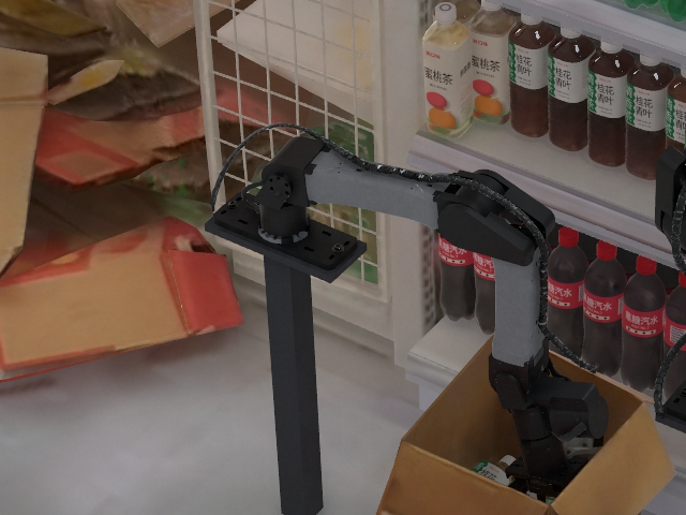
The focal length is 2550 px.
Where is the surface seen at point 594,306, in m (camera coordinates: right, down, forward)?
(0.363, 0.070, 3.681)

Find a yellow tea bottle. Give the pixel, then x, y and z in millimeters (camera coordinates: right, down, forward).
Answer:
[449, 54], at (146, -278, 3494)

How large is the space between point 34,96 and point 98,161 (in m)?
0.18

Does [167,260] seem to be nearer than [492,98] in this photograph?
No

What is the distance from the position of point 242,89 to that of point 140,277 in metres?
0.40

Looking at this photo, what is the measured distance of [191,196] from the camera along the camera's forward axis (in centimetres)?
435.7

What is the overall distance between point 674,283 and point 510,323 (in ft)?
1.53

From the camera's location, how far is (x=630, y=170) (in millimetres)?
3501

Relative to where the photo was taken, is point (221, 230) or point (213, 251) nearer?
point (221, 230)

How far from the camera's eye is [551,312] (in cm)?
374.1

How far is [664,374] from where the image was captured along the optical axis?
3.11 metres

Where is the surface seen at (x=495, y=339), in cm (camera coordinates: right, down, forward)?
(19.9, 10.7, 331.4)

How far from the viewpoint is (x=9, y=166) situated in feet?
13.73

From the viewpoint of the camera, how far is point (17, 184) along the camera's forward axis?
414.9 centimetres

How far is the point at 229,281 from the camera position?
4.05 meters

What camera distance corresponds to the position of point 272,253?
3.40 meters

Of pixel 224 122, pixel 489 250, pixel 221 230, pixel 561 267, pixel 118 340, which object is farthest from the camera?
pixel 224 122

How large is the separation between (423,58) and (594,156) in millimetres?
272
